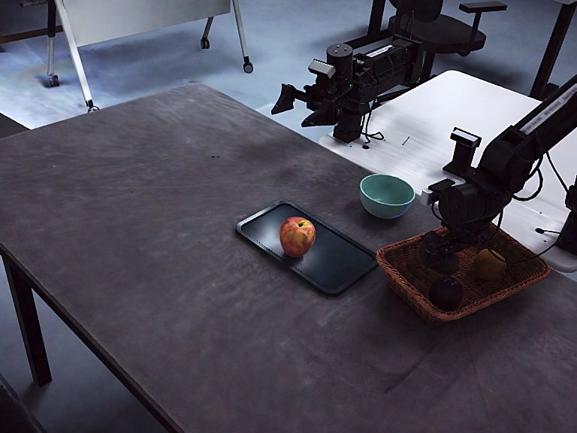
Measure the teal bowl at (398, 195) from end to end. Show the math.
Actual size ≈ 11.8 cm
Edges: (360, 196), (414, 196)
Apparent size = 414 − 360 = 54 px
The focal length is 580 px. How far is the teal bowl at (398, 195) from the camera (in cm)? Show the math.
Distance from the camera = focal length × actual size ÷ apparent size = 580 × 11.8 ÷ 54 = 126.7 cm
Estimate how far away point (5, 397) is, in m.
1.680
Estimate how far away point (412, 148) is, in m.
1.534
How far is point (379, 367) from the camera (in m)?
0.940
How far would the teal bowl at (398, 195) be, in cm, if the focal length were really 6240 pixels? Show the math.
Distance from the camera = focal length × actual size ÷ apparent size = 6240 × 11.8 ÷ 54 = 1363.6 cm
